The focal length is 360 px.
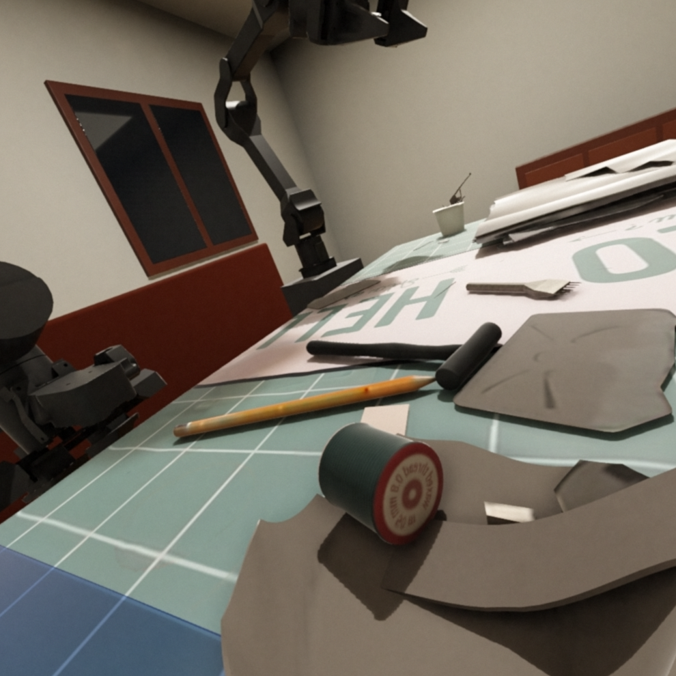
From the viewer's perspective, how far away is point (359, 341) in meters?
0.278

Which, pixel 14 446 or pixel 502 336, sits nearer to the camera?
pixel 502 336

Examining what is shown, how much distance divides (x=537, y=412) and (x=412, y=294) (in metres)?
0.232

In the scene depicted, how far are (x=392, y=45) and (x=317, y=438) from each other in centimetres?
62.1

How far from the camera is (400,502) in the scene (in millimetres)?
92

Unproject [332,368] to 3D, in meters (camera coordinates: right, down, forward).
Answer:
(-0.004, 0.021, 0.246)

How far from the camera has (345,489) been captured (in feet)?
0.316

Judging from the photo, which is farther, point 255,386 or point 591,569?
point 255,386

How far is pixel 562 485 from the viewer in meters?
0.086

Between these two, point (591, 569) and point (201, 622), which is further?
point (201, 622)

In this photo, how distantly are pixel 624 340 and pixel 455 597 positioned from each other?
132mm

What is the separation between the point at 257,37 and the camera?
24.67 inches

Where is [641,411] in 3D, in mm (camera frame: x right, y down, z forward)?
(95, 23, 112)

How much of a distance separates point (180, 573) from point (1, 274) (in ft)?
0.793

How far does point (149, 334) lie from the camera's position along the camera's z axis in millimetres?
1150

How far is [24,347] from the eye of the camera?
0.258 metres

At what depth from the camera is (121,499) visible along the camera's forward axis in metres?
0.183
